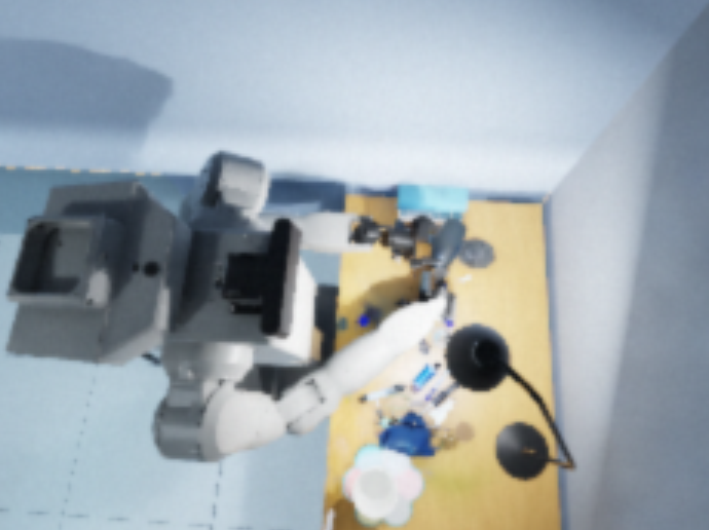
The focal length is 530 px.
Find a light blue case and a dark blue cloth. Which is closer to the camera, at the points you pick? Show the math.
Light blue case: at (442, 198), depth ≈ 158.2 cm
Dark blue cloth: at (396, 436), depth ≈ 138.3 cm
Compare the depths: 138.3 < 158.2
Closer: dark blue cloth
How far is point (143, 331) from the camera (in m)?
0.75
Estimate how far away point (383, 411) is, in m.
1.43
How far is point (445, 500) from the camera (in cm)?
135.8
